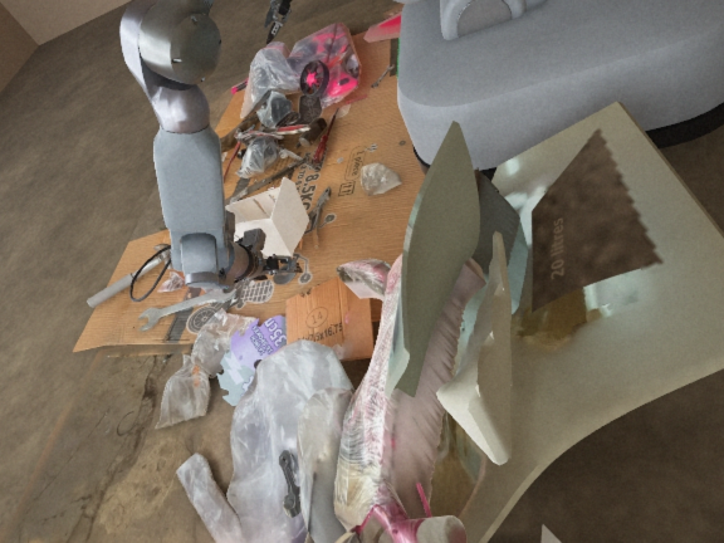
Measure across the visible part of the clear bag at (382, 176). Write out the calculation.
Real size: about 9.3 cm
Edge pixels: (361, 182), (397, 173)
Apparent size = sqrt((397 - 361)^2 + (182 - 173)^2) = 37 px
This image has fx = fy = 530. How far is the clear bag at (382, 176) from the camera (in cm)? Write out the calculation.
Depth = focal length * real size / apparent size = 530 * 9.3 / 37 = 133.2 cm
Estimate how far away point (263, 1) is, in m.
2.391
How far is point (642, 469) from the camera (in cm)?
69.6
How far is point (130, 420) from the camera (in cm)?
114.3
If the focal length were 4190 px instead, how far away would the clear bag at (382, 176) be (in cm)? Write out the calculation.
Depth = focal length * real size / apparent size = 4190 * 9.3 / 37 = 1053.2 cm
